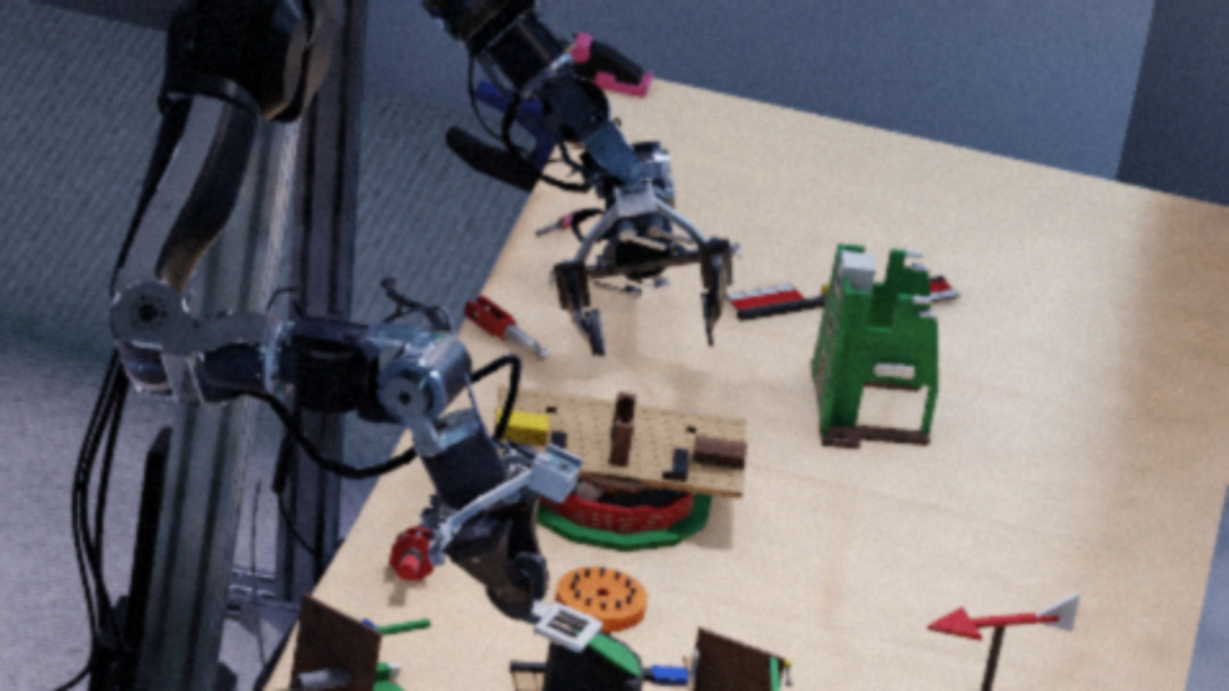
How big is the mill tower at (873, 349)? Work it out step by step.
True size ≈ 16.2 cm
Endpoints: (873, 261), (873, 440)
Apparent size = 440 - 261 = 179 px
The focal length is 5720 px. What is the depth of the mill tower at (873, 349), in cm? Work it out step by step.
Depth = focal length × true size / apparent size = 5720 × 16.2 / 179 = 517.7 cm
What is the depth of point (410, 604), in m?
4.751
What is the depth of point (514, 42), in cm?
506.3
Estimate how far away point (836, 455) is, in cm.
501.9
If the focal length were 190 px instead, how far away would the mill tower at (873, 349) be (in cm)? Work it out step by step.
Depth = focal length × true size / apparent size = 190 × 16.2 / 179 = 17.2 cm
